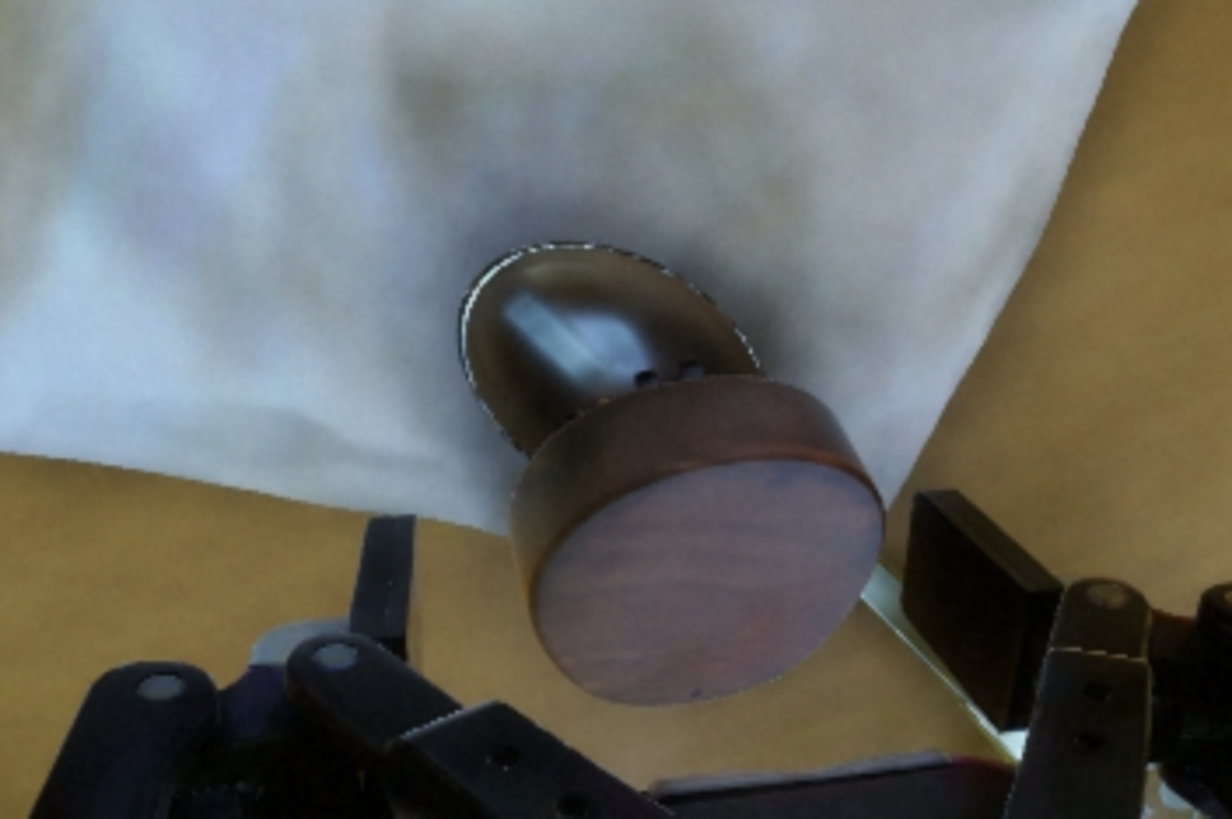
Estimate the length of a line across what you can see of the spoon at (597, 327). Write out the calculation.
Physical size ≈ 3.5 cm
Opposite edges: (465, 375), (703, 290)
Apparent size = √((703 - 465)² + (375 - 290)²) = 253 px
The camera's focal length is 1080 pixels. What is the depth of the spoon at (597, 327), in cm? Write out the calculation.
Distance from the camera = focal length · physical size / apparent size = 1080 · 3.5 / 253 = 14.9 cm
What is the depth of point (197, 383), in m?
0.162
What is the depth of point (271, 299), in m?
0.157
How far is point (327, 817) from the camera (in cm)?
11.0
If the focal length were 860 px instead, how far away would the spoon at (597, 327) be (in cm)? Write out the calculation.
Distance from the camera = focal length · physical size / apparent size = 860 · 3.5 / 253 = 11.9 cm
